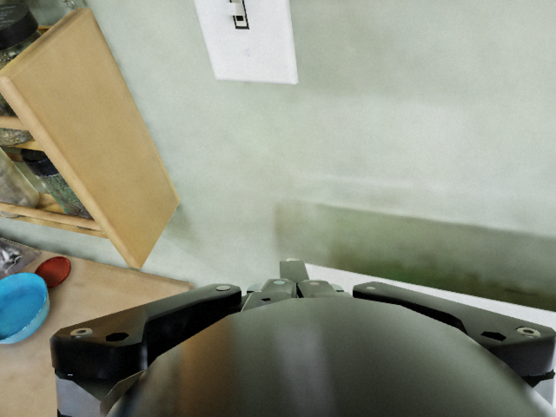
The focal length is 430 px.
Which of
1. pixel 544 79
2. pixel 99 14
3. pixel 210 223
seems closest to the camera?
pixel 544 79

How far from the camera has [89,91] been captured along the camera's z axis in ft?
1.14

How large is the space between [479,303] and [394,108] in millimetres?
159

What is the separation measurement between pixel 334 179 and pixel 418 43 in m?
0.15

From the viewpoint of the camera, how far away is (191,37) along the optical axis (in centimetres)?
33.3

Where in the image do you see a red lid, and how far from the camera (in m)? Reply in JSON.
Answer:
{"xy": [52, 279], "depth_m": 0.696}

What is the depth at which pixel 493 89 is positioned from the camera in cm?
29.0

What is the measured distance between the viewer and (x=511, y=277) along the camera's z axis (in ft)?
1.41

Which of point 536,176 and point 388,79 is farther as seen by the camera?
point 536,176

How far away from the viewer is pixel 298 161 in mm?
399

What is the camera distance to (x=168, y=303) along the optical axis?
0.13 metres

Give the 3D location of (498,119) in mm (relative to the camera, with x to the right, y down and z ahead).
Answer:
(156, -63, 306)

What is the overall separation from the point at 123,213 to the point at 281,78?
199 millimetres

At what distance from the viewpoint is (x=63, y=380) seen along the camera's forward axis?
0.10 meters

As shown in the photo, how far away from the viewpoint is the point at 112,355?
3.84 inches

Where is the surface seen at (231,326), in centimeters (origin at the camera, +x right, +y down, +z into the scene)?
(-0.6, 1.5, 5.5)

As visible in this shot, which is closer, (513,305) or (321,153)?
(513,305)

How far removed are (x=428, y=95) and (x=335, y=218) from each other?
17.2cm
